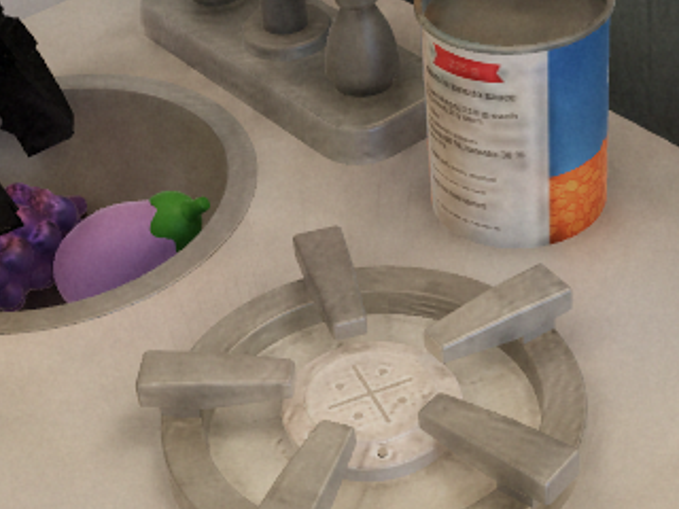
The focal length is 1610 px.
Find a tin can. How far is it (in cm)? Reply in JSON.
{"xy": [512, 136], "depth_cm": 52.8}
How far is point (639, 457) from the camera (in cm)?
47.5
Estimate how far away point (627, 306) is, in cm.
52.7
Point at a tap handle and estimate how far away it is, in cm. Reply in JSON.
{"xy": [370, 51], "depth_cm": 60.1}
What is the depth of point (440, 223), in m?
0.57
